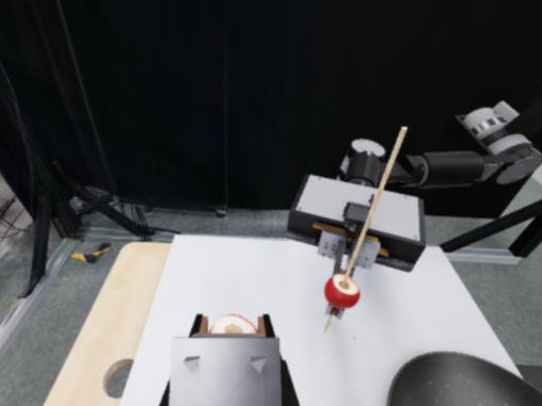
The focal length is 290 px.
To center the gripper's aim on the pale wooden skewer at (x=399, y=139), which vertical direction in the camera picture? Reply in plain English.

To face the pale wooden skewer at (x=399, y=139) head-on, the arm should shift in its camera frame up.

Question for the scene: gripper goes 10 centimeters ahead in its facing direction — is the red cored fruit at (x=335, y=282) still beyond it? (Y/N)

N

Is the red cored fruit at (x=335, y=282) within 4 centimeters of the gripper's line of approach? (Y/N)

N

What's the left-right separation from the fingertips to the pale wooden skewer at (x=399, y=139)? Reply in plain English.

The sideways correction needed to align the end effector with the pale wooden skewer at (x=399, y=139) is 9.1 centimeters right.

